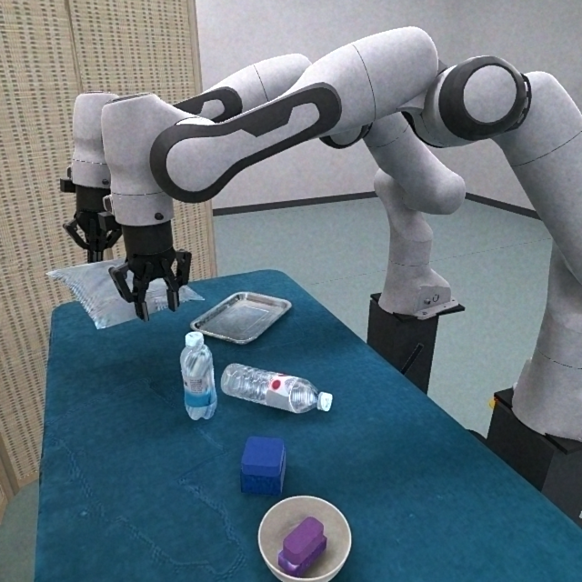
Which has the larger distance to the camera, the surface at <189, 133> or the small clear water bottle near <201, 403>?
the small clear water bottle near <201, 403>

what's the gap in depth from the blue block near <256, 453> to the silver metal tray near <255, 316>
53.1 cm

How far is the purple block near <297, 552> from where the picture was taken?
55.3 cm

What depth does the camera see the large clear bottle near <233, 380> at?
87.7 cm

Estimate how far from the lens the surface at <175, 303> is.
78.3 cm

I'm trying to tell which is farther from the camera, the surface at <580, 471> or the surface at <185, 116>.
the surface at <580, 471>

